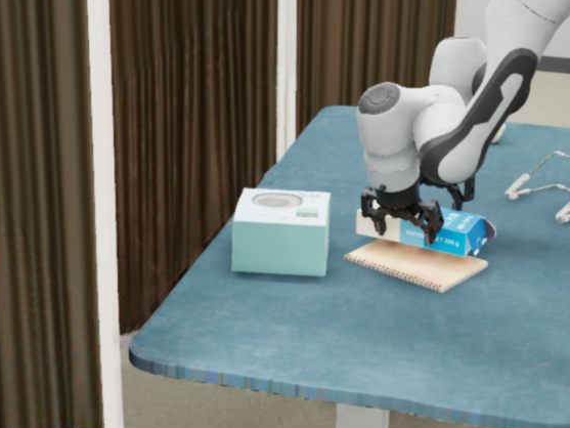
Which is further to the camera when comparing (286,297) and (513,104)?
(286,297)

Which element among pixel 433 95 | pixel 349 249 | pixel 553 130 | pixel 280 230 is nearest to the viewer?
pixel 433 95

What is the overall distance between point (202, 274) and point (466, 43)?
2.071ft

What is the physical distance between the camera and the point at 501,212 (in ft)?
8.10

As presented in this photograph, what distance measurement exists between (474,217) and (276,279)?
1.245 feet

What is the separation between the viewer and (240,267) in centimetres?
217.0

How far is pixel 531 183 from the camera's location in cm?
262.7

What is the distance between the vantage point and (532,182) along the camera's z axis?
263.3 cm

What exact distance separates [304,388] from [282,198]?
1.718 feet

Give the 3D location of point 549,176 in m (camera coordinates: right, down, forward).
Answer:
(0.574, -0.081, 2.671)

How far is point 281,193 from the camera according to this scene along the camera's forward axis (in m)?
2.27

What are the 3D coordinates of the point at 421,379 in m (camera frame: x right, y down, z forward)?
(0.203, 0.246, 1.830)

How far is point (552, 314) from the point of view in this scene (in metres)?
2.04

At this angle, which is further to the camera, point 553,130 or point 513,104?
point 553,130

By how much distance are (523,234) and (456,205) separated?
0.591 ft

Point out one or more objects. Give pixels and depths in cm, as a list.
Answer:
- folding wire stand (559,217): 241.1 cm

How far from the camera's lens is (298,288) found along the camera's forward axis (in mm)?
2115

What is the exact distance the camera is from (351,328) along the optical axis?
1.98m
